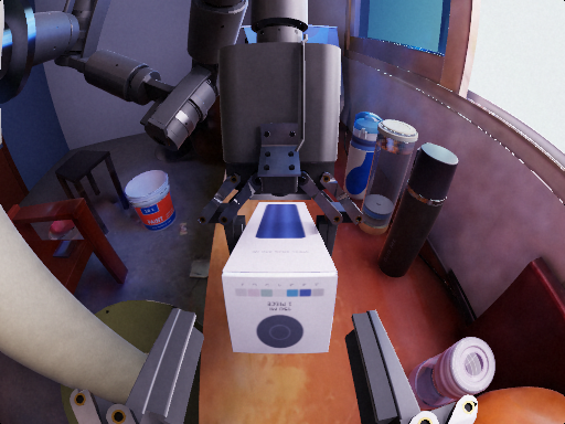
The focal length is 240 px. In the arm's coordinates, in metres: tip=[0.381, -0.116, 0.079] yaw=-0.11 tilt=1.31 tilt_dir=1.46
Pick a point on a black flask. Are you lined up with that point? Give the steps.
Black flask: at (408, 237)
Going straight down, the gripper lands at: (275, 333)
Error right in the image ≈ 0.197 m
Error up in the image ≈ 0.169 m
Image right, in the arm's axes = (cos(yaw), sin(yaw)) = (cos(-0.11), sin(-0.11)) = (0.994, -0.110)
Image up, in the arm's axes = (-sin(yaw), cos(yaw)) = (0.110, 0.994)
Move = error right * image right + error up * image up = 0.197 * (0.994, -0.110) + 0.169 * (0.110, 0.994) = (0.214, 0.146) m
Target = tip + move = (0.381, -0.116) + (0.214, 0.146) = (0.595, 0.030) m
Distance to move = sqrt(0.214^2 + 0.146^2) = 0.259 m
Lined up (within 0.02 m)? 0.259 >= 0.02, so no
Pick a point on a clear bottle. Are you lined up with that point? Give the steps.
Clear bottle: at (376, 193)
Going straight down, the gripper lands at: (275, 333)
Error right in the image ≈ 0.177 m
Error up in the image ≈ 0.283 m
Image right, in the arm's axes = (cos(yaw), sin(yaw)) = (cos(-0.11), sin(-0.11)) = (0.994, -0.110)
Image up, in the arm's axes = (-sin(yaw), cos(yaw)) = (0.110, 0.994)
Move = error right * image right + error up * image up = 0.177 * (0.994, -0.110) + 0.283 * (0.110, 0.994) = (0.207, 0.262) m
Target = tip + move = (0.381, -0.116) + (0.207, 0.262) = (0.588, 0.146) m
Distance to move = sqrt(0.207^2 + 0.262^2) = 0.334 m
Lined up (within 0.02 m)? 0.334 >= 0.02, so no
